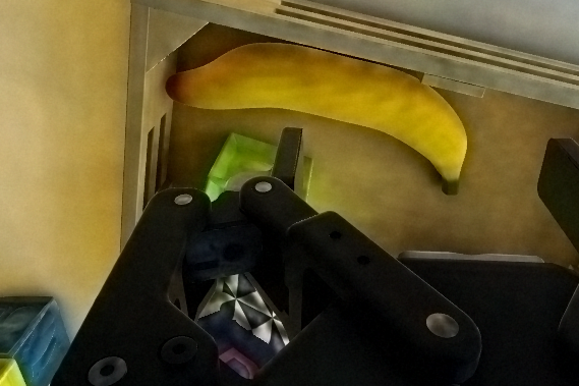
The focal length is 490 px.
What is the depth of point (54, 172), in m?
0.33
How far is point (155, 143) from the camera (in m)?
0.28
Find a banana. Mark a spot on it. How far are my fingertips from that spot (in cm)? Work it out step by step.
Where the fingertips would meet: pixel (424, 147), depth ≈ 17.4 cm
Banana: pixel (303, 80), depth ≈ 24.6 cm
Ahead = object depth − fingertip depth = 24.6 − 17.4 = 7.2 cm
Right of the fingertips ≈ -4.5 cm
Down from the fingertips ≈ -3.4 cm
Distance = √(ahead² + right² + down²) = √(7.2² + (-4.5)² + (-3.4)²) = 9.1 cm
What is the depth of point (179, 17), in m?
0.22
